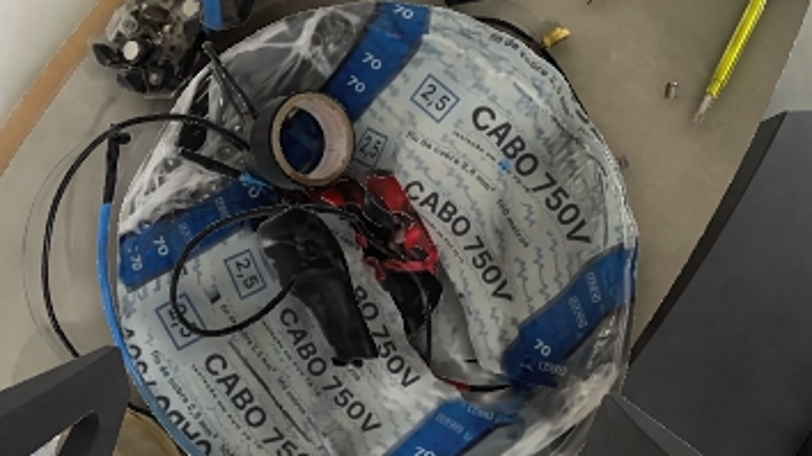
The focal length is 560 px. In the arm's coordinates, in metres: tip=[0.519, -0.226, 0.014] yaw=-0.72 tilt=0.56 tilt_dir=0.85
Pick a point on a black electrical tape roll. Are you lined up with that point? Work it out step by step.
Black electrical tape roll: at (336, 161)
Going straight down, the gripper lands at: (370, 340)
Gap right in the picture ~ -0.022 m
Gap up in the picture ~ 0.072 m
Picture right, in the arm's axes = (cos(yaw), sin(yaw)) = (cos(-0.72), sin(-0.72)) = (0.752, -0.659)
Picture up, in the arm's axes = (-sin(yaw), cos(yaw)) = (0.659, 0.752)
Move = gap right * picture right + gap up * picture up = -0.022 * (0.752, -0.659) + 0.072 * (0.659, 0.752) = (0.031, 0.069) m
Goal = tip + move = (0.519, -0.226) + (0.031, 0.069) = (0.550, -0.157) m
Distance to move = sqrt(0.031**2 + 0.069**2) = 0.076 m
Lined up (within 0.02 m)? 0.076 >= 0.02, so no
